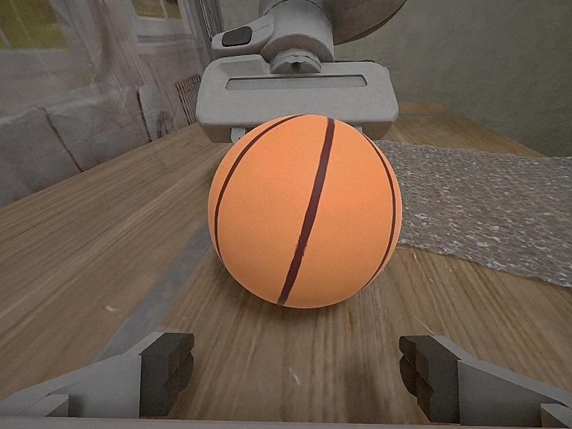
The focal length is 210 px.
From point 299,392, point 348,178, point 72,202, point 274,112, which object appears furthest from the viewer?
point 72,202

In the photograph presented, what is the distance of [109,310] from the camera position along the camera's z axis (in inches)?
5.86

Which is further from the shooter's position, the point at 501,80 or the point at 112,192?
the point at 501,80

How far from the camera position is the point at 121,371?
0.198ft

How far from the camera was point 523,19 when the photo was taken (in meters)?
0.64

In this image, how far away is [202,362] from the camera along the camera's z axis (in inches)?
4.84

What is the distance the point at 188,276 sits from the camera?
0.17m

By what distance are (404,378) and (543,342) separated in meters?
0.13

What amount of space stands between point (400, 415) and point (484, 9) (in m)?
1.04

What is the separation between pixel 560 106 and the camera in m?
0.72

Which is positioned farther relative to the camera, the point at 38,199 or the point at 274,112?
the point at 38,199

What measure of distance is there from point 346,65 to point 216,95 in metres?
0.14

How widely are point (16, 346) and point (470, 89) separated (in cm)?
114.4

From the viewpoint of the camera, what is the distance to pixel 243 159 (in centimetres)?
9.8

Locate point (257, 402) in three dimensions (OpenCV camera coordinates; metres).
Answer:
(-0.014, 0.095, 0.108)

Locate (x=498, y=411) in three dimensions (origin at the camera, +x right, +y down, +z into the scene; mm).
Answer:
(54, 50, 55)

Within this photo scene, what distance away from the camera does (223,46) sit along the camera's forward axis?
0.21 metres
